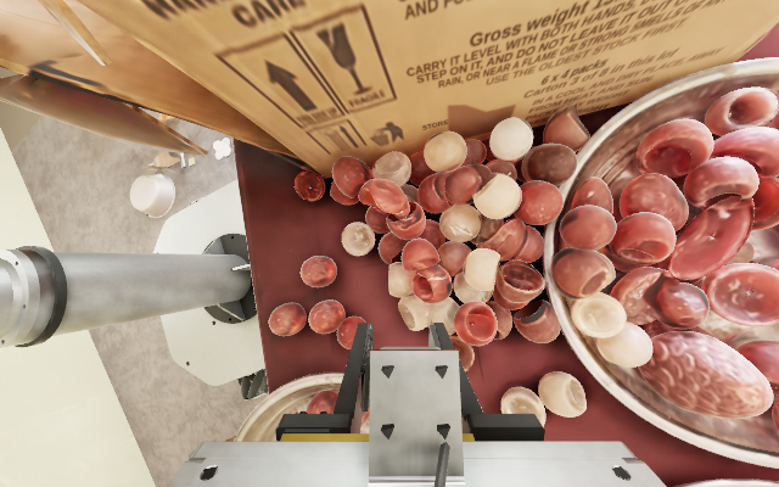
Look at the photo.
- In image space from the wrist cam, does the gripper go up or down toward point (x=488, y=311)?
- Up
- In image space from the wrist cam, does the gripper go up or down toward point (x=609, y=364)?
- Down
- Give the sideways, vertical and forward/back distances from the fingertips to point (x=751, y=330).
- Right by 9.8 inches; up by 0.1 inches; forward by 0.4 inches
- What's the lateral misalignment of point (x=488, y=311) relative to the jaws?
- Right by 2.6 inches
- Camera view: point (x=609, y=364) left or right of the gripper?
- Right
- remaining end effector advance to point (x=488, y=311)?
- Roughly 0.9 inches
